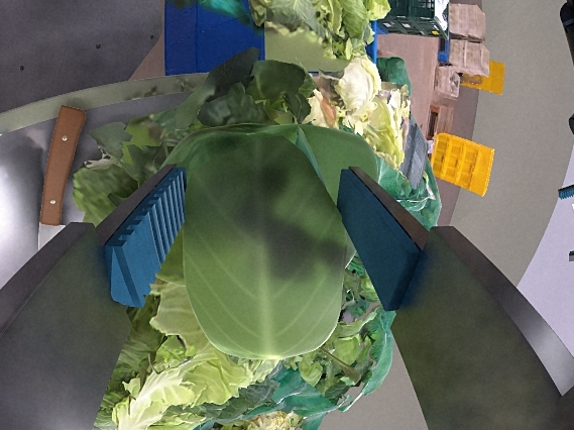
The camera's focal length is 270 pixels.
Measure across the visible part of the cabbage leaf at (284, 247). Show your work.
Real size ≈ 5.6 cm
Opposite edges: (182, 247), (346, 247)
Apparent size = 346 - 182 = 164 px
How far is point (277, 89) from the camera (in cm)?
24.2
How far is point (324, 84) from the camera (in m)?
0.33
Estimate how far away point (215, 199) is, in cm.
8.2
